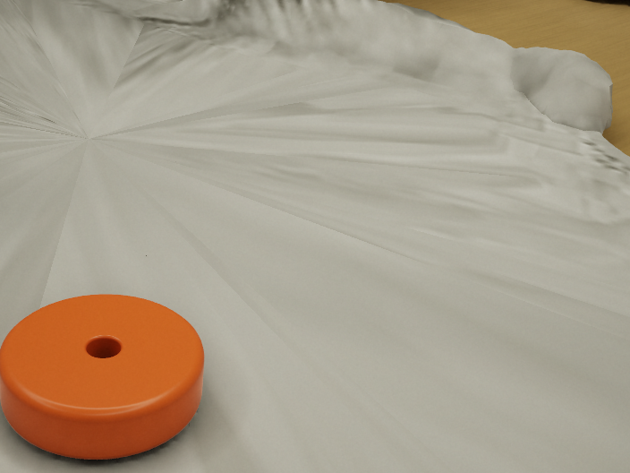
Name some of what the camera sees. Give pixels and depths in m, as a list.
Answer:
- orange ring block [80,384]: 0.149 m

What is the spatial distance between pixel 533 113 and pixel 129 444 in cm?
21.7

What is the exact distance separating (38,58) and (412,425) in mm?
210

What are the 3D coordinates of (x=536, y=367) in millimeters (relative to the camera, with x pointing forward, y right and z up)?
(188, 47, -28)

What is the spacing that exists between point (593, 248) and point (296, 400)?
107 mm

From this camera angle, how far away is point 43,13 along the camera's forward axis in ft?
1.175

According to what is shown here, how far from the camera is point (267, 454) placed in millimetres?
156

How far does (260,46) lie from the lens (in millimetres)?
352

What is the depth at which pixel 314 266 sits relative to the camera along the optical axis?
213mm

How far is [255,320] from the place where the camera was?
191mm

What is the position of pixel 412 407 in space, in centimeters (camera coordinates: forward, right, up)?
(17.2, 1.9, -3.3)

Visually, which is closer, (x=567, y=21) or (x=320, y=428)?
(x=320, y=428)

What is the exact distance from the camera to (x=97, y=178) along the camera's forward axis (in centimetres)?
24.0

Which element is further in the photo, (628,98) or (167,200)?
(628,98)

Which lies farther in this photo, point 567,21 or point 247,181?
point 567,21

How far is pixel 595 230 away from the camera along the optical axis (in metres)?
0.248

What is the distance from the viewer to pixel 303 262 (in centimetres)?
21.5

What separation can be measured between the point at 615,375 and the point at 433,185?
0.089m
